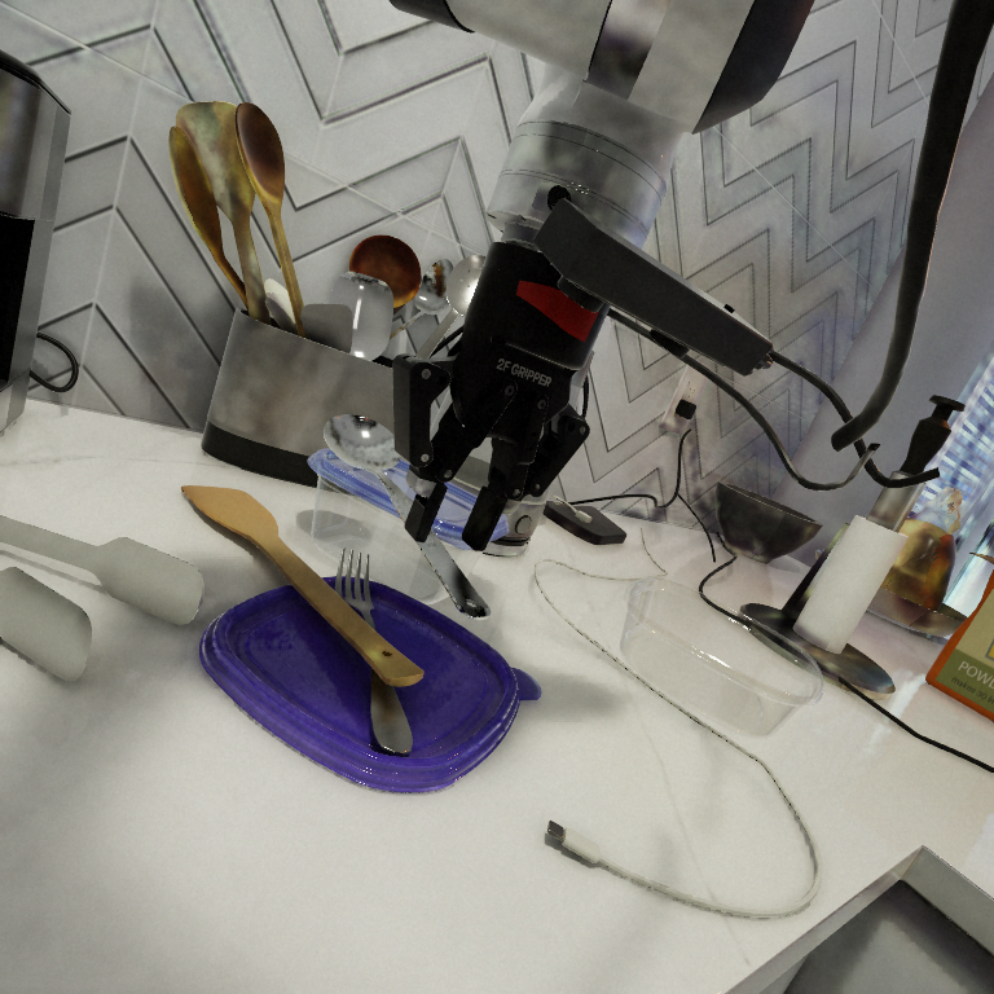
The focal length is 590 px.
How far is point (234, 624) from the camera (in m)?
0.34
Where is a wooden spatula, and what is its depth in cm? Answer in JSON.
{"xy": [246, 524], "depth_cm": 45.0}
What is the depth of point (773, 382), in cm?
120.9
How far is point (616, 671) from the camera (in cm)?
48.2
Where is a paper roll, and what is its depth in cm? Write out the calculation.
Location: (828, 608)
Endpoints: (815, 645), (881, 526)
Span in the image = sqrt((881 - 815)**2 + (645 - 526)**2) = 136 px
Physical span ~ 15.8 cm
Distance from the camera = focal length * physical span / span in the image = 590 * 15.8 / 136 = 68.5 cm
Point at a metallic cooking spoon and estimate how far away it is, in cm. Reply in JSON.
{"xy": [374, 452], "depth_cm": 50.9}
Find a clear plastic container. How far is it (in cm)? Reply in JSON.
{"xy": [751, 695], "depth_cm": 43.4}
